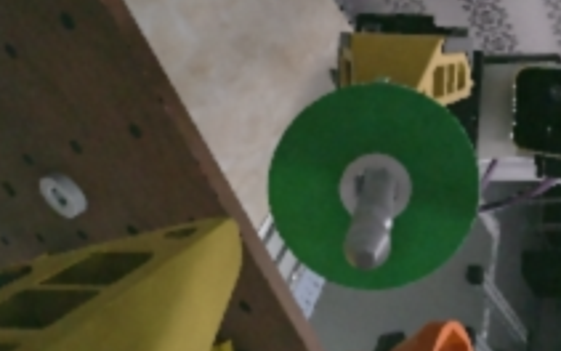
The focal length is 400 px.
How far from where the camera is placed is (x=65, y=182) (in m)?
0.211

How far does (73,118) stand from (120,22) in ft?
0.182

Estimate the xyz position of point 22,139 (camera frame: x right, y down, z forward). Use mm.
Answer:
(-95, -22, 216)

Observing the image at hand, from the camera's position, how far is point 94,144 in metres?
0.185

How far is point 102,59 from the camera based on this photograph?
0.152 meters

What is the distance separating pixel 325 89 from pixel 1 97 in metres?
0.453

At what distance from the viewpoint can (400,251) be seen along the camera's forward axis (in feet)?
0.339

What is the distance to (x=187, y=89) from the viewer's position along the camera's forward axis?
0.476m

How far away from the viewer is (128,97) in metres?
0.155

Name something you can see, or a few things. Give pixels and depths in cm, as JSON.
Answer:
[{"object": "wheel", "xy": [301, 200], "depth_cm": 10.7}, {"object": "grey peg", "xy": [376, 237], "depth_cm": 7.1}]

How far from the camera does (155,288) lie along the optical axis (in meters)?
0.083

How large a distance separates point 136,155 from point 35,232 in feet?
0.381

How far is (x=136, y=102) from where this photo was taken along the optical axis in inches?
6.06

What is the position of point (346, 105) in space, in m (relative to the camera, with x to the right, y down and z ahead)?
(0.017, -0.017, 0.096)
